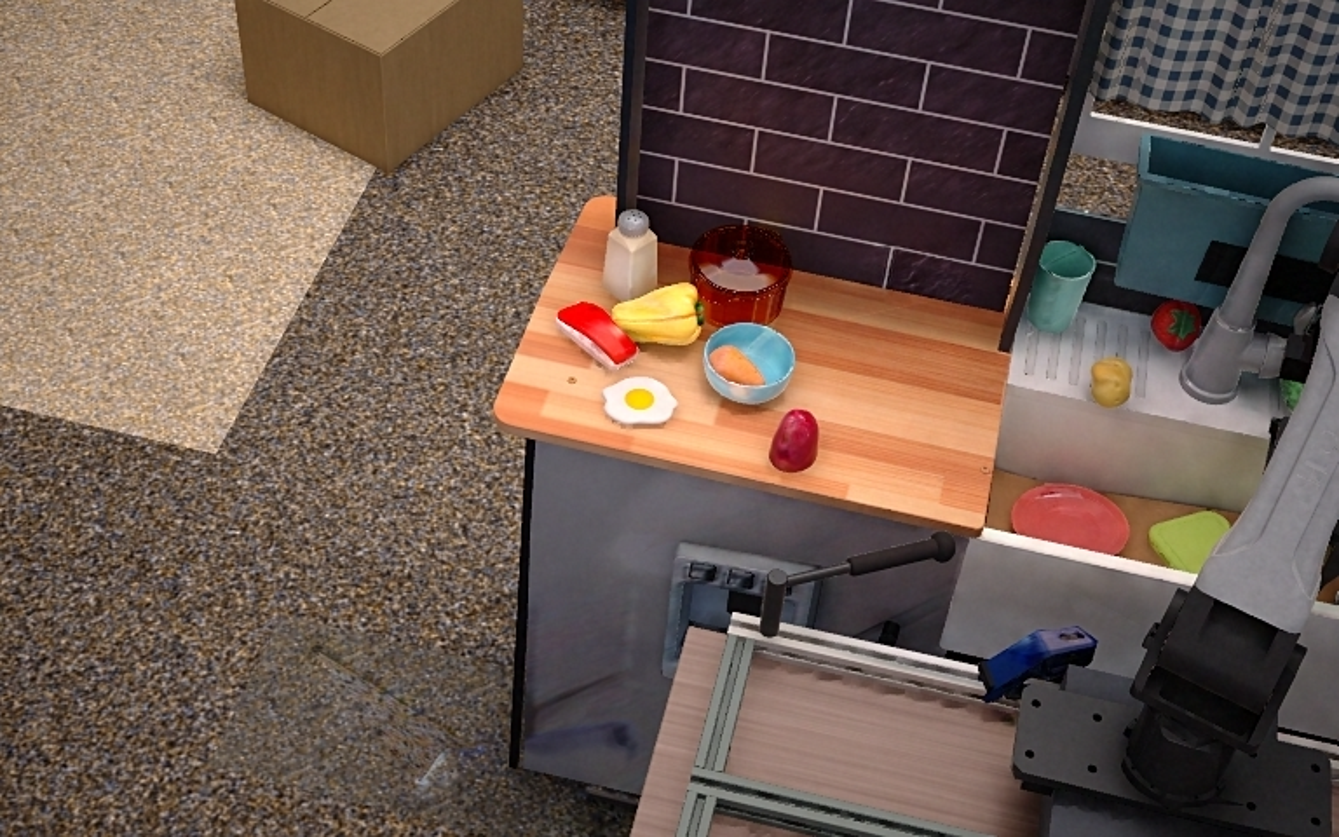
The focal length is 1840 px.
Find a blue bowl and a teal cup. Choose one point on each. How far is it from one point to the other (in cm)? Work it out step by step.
Blue bowl: at (761, 353), depth ≈ 149.9 cm
Teal cup: at (1052, 314), depth ≈ 152.5 cm
Gap in the image plane ≈ 24.4 cm
Depth gap = 152.5 − 149.9 = 2.6 cm
Distance = √(gap in the image plane² + depth gap²) = √(24.4² + 2.6²) = 24.5 cm
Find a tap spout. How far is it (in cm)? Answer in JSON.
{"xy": [1273, 227], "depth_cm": 138.1}
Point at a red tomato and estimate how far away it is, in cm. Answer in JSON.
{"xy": [1175, 319], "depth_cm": 151.9}
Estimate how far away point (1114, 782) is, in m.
1.162
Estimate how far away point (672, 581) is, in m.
1.534
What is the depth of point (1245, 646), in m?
1.080
